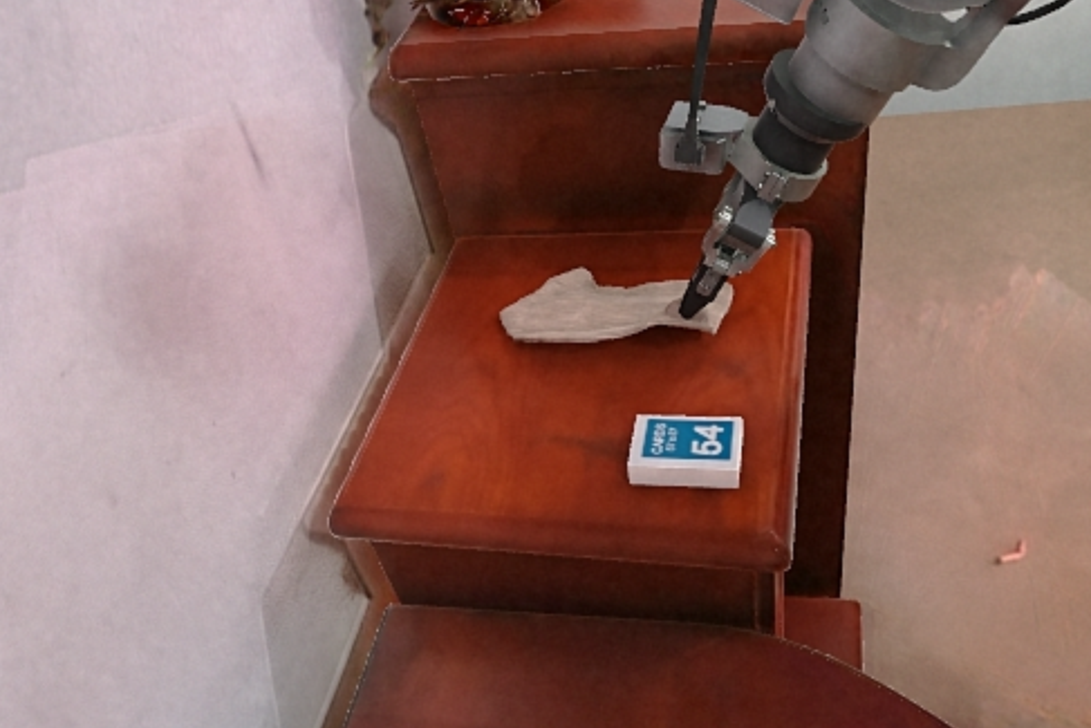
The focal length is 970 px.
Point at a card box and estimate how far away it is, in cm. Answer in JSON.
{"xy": [709, 455], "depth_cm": 68.3}
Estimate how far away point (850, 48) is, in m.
0.526
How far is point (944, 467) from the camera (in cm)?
178.9
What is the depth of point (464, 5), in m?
0.838
